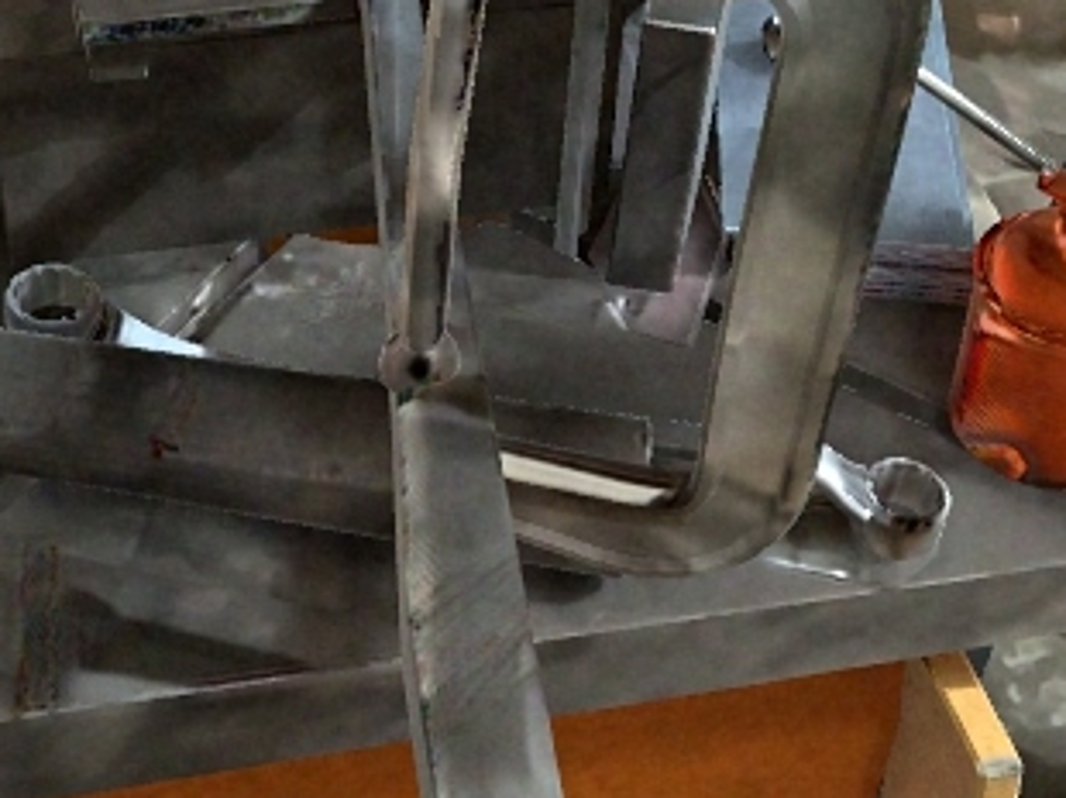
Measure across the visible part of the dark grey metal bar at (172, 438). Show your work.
Physical size ≈ 4.9 cm
Opposite edges: (163, 498), (187, 354)
Size in pixels = √((187 − 163)² + (498 − 354)²) = 146 px
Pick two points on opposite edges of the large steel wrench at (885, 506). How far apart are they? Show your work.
Physical size ≈ 3.9 cm
Opposite edges: (832, 499), (945, 515)
Size in pixels = √((945 − 832)² + (515 − 499)²) = 114 px
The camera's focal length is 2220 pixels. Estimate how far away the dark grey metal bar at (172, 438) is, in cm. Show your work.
Distance = focal length × physical size ÷ size in pixels = 2220 × 4.9 ÷ 146 = 74.5 cm
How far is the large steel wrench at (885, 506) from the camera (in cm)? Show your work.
Distance = focal length × physical size ÷ size in pixels = 2220 × 3.9 ÷ 114 = 75.9 cm
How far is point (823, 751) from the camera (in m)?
0.915
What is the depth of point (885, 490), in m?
0.782
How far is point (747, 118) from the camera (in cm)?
89.2
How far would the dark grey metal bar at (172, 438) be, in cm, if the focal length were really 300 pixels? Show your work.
Distance = focal length × physical size ÷ size in pixels = 300 × 4.9 ÷ 146 = 10.1 cm
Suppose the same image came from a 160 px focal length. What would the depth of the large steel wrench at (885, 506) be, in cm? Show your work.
Distance = focal length × physical size ÷ size in pixels = 160 × 3.9 ÷ 114 = 5.5 cm
